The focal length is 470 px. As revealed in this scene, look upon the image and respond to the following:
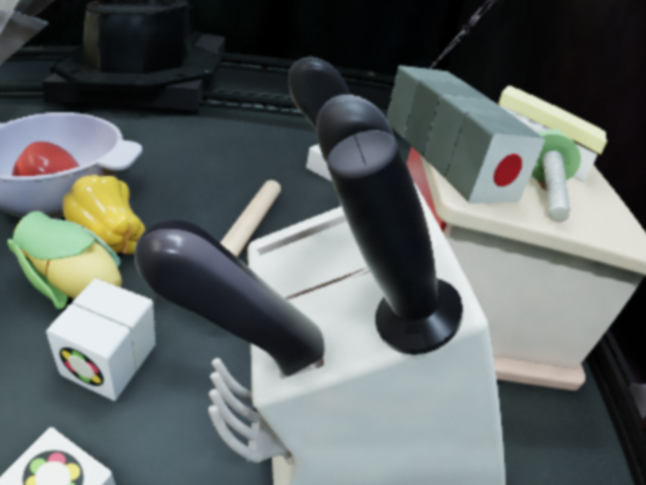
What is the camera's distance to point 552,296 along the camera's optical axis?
24.9 centimetres

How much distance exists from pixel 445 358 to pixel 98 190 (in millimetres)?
244

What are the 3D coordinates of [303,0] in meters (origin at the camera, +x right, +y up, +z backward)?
(-0.016, 0.352, -0.626)

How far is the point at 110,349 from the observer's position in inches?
7.68

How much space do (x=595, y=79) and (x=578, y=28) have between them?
0.059 m

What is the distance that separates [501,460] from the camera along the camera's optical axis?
0.168m

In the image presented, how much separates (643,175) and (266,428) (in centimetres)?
32.5

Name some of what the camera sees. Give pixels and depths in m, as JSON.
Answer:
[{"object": "grey-green block", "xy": [441, 141], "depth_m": 0.231}, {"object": "toy fork", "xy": [266, 442], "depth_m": 0.137}, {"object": "black-handled utensil", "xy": [405, 244], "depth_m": 0.093}]

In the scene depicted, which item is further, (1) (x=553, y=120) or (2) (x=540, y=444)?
(1) (x=553, y=120)

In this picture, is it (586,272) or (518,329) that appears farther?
(518,329)

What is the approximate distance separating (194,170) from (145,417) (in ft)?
0.818

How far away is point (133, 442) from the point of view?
0.651ft

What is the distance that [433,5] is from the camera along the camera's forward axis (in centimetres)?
64.4

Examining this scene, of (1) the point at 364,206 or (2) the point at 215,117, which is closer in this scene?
(1) the point at 364,206

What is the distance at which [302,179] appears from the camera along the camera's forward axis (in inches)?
16.82

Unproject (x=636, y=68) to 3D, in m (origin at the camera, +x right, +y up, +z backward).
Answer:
(0.255, 0.136, -0.302)

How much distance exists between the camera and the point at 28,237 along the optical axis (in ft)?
0.793

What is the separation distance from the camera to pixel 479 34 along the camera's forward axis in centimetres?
58.3
